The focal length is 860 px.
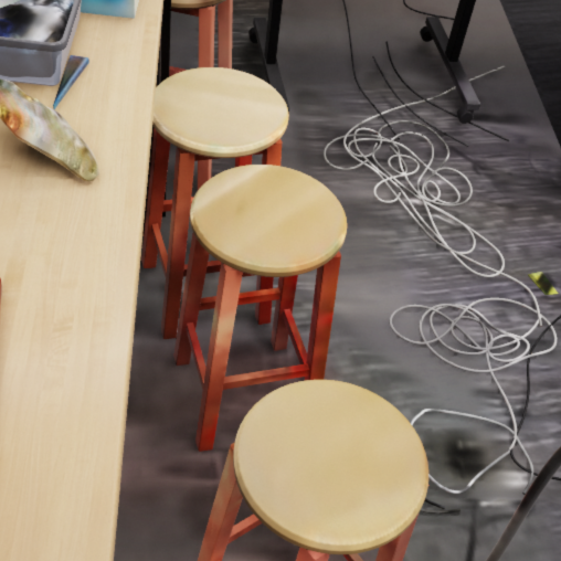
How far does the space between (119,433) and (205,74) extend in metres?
1.271

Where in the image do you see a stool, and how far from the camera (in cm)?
(316, 476), 140.5 cm

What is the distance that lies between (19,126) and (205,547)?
91.0cm

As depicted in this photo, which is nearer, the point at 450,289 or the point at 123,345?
the point at 123,345

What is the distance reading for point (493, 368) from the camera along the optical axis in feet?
8.035

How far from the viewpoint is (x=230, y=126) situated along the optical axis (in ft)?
6.554

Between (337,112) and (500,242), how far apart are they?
2.661 feet

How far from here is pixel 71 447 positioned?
1.045m

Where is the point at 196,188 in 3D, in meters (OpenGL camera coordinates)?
(-0.277, 0.302, -2.828)

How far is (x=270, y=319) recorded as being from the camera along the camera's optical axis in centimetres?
245.3

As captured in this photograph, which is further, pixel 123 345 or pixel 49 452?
pixel 123 345

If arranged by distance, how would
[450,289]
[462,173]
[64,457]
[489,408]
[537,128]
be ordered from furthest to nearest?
[537,128], [462,173], [450,289], [489,408], [64,457]

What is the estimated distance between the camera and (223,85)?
210.6 cm

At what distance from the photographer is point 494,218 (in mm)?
2900

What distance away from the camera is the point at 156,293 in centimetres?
249.3

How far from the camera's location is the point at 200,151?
1943mm

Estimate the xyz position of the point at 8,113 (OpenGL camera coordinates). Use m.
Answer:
(-0.418, 0.257, -1.322)

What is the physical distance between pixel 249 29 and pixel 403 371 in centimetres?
176.9
